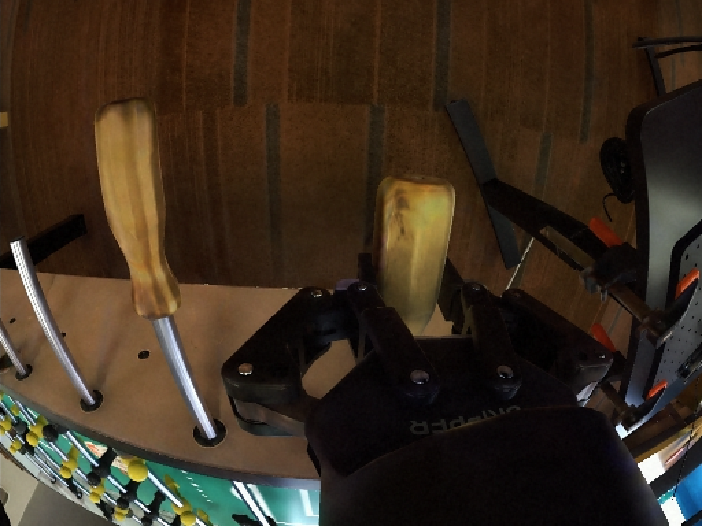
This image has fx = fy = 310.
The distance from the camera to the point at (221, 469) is 195 millimetres.
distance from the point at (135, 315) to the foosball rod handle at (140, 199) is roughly 334 millimetres
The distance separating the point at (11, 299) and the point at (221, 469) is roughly 598 millimetres.
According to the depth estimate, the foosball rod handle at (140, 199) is 124 millimetres from the camera.
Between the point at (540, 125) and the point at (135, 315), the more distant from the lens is the point at (540, 125).
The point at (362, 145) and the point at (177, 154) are 612 millimetres apart.
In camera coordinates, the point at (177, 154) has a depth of 868 millimetres.
